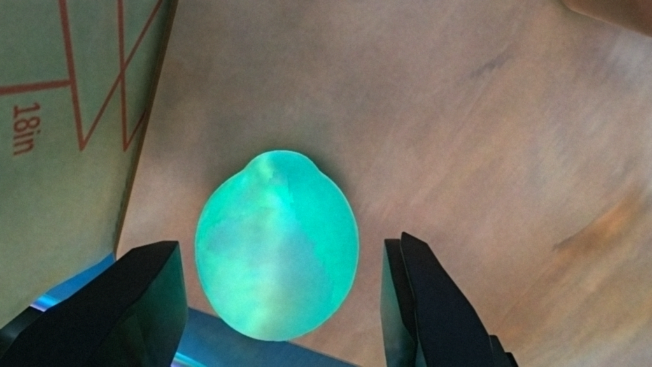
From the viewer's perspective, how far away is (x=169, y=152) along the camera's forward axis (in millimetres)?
140

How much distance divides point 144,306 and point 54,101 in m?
0.055

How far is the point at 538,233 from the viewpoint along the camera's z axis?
14.0 cm

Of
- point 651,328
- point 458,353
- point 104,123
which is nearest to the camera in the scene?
point 458,353

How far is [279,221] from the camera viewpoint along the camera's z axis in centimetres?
10.0

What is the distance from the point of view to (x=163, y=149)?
0.457ft

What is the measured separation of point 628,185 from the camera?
0.130 metres

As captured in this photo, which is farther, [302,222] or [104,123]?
[104,123]

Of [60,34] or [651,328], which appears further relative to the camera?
[651,328]

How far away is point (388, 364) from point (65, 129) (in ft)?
0.328

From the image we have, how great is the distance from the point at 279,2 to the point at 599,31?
3.48 inches

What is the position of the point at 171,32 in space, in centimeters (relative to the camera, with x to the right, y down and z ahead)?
(-4.6, -4.5, 12.2)

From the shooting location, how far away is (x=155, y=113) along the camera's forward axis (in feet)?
0.439

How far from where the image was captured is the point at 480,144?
12.8cm

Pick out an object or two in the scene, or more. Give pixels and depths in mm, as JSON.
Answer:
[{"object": "turquoise toy lemon", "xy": [277, 218], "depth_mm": 100}]

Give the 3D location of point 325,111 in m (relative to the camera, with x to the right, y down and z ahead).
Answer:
(0.000, -0.023, 0.128)

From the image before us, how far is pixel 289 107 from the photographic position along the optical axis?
0.129 meters

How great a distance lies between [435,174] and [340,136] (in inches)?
1.34
